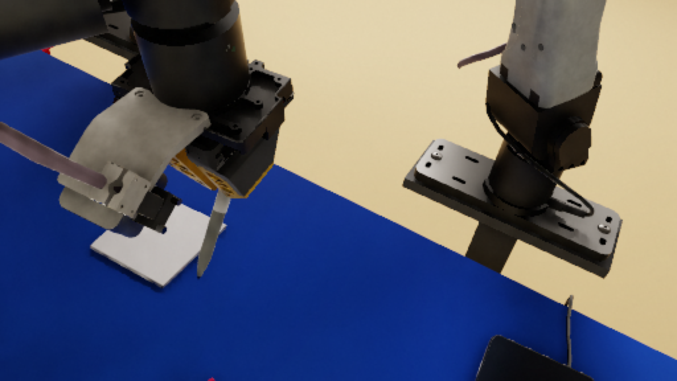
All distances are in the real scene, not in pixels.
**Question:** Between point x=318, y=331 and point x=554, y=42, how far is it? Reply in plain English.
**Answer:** I get 27.7 cm.

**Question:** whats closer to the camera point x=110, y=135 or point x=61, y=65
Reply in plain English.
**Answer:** It looks like point x=110, y=135 is nearer.

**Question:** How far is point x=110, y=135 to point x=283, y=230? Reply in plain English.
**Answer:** I get 23.2 cm.

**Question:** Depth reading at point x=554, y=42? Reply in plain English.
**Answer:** 41.8 cm from the camera.

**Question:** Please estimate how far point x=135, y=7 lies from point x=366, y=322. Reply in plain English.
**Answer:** Around 29.2 cm, point to point.

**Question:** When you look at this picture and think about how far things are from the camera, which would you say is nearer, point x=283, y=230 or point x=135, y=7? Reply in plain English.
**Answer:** Pretty sure it's point x=135, y=7.

